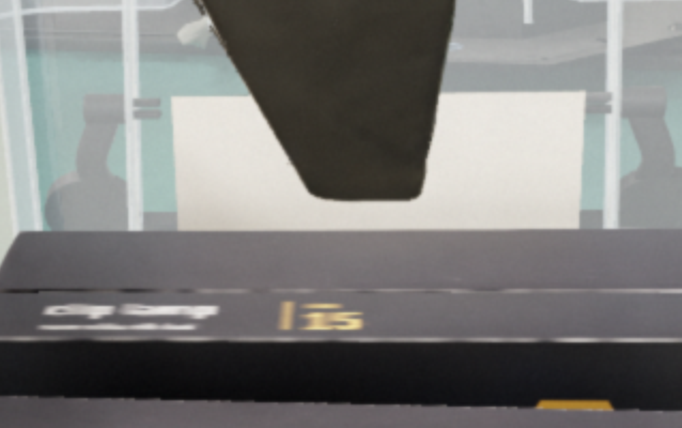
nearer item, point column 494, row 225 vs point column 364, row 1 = point column 364, row 1
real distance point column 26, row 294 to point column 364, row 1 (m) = 0.168
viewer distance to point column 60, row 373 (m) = 0.296
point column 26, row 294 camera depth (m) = 0.312
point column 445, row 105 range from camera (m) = 0.371
